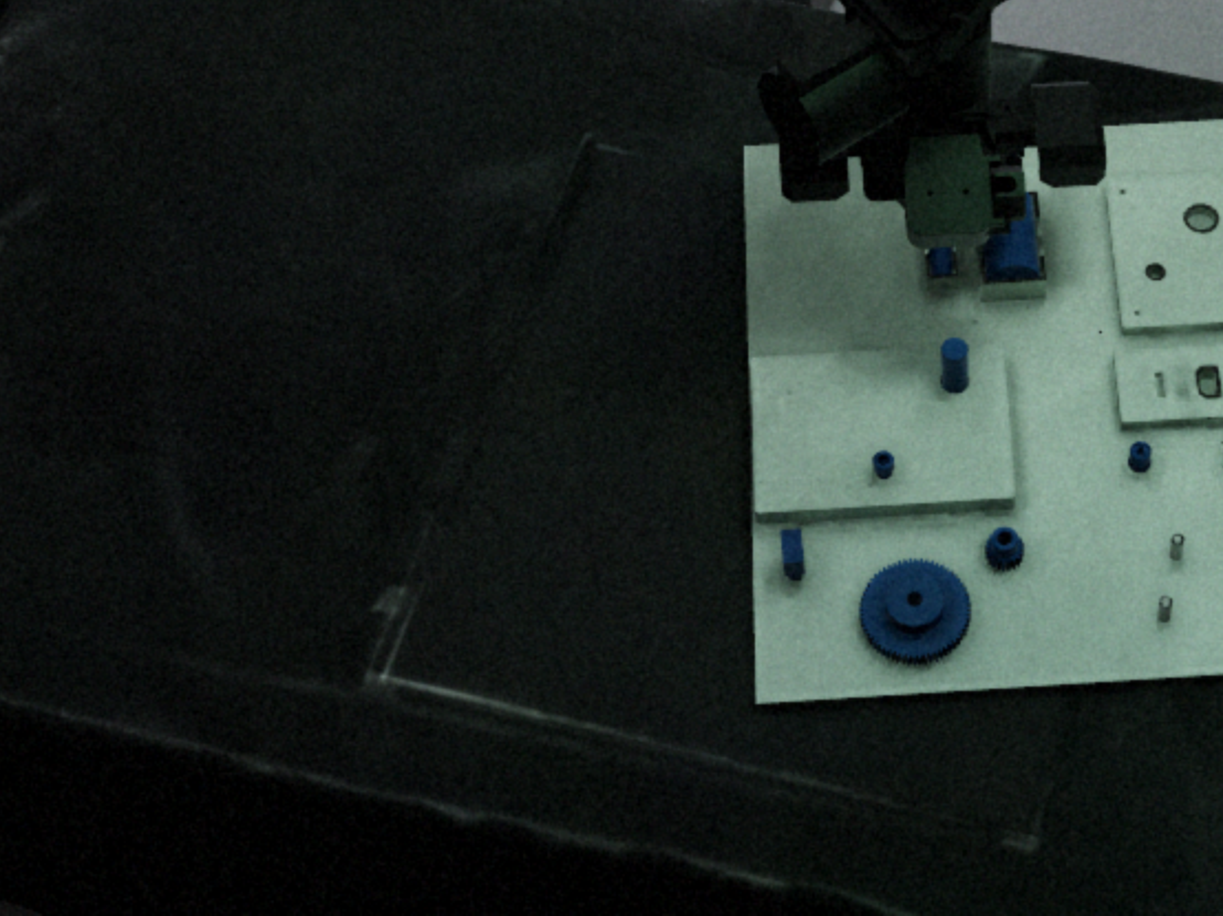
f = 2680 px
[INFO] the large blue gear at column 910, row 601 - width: 0.06 m
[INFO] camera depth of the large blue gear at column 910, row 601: 1.50 m
